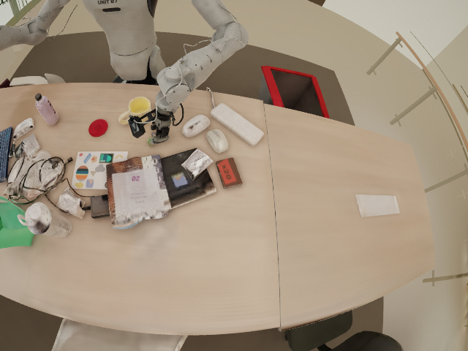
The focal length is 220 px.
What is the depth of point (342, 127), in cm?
114.2
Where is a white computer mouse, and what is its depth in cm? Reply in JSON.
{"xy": [194, 129], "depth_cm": 84.5}
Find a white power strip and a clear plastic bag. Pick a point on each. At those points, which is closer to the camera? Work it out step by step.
White power strip: at (235, 118), depth ≈ 91.6 cm
Clear plastic bag: at (17, 189), depth ≈ 55.0 cm
Depths: 55.0 < 91.6
Closer to the camera: clear plastic bag
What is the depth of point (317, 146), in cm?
102.6
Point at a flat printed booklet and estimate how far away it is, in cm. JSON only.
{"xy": [130, 201], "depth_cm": 67.0}
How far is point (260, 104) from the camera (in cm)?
103.1
